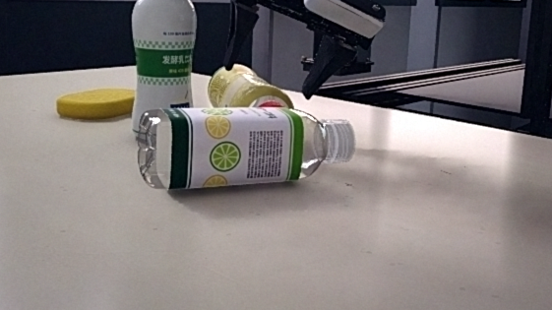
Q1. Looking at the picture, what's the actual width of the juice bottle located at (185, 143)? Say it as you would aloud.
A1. seven centimetres

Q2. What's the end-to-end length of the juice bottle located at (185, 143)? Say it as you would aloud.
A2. seventeen centimetres

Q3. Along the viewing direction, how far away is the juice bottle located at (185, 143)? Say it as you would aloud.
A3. forty-seven centimetres

